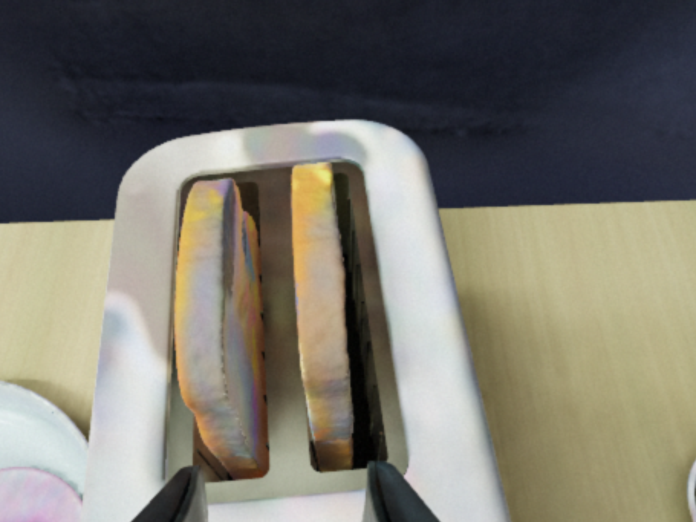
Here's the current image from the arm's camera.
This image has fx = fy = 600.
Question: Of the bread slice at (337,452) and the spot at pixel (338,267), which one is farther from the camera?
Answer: bread slice at (337,452)

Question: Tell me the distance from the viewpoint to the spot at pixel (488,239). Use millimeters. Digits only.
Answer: 427

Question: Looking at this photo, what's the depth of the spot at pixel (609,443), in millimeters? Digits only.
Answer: 352

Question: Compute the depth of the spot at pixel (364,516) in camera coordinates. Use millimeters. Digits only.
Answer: 87

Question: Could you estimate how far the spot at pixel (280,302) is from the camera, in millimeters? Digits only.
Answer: 220

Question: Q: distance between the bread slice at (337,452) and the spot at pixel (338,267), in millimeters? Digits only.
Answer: 86

